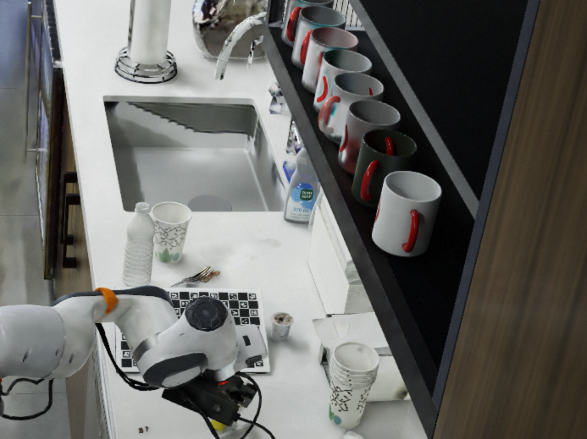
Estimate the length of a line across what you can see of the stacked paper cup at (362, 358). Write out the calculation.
True span ≈ 8.5 cm
Edge pixels: (333, 358), (379, 358)
Span in pixels = 379 − 333 = 46 px
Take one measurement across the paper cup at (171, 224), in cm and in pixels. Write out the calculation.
True span ≈ 13.5 cm
Edge pixels: (171, 202), (171, 263)
Span in pixels = 263 − 202 = 61 px
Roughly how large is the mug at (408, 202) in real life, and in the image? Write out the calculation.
True span ≈ 12.2 cm
Edge pixels: (395, 255), (416, 172)
Span in pixels = √((416 − 395)² + (255 − 172)²) = 86 px
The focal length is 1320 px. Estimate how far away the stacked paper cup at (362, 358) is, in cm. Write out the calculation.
Distance from the camera = focal length × true span / span in pixels = 1320 × 8.5 / 46 = 243.9 cm
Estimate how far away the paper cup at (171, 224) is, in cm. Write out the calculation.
Distance from the camera = focal length × true span / span in pixels = 1320 × 13.5 / 61 = 292.1 cm
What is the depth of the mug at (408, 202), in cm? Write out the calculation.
Distance from the camera = focal length × true span / span in pixels = 1320 × 12.2 / 86 = 187.3 cm
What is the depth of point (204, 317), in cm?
217.7
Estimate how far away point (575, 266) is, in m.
1.22
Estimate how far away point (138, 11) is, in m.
3.52
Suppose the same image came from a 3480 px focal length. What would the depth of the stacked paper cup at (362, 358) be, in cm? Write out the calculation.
Distance from the camera = focal length × true span / span in pixels = 3480 × 8.5 / 46 = 643.0 cm
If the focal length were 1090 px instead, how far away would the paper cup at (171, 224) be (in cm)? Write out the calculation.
Distance from the camera = focal length × true span / span in pixels = 1090 × 13.5 / 61 = 241.2 cm
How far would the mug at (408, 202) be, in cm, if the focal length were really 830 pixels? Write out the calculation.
Distance from the camera = focal length × true span / span in pixels = 830 × 12.2 / 86 = 117.7 cm
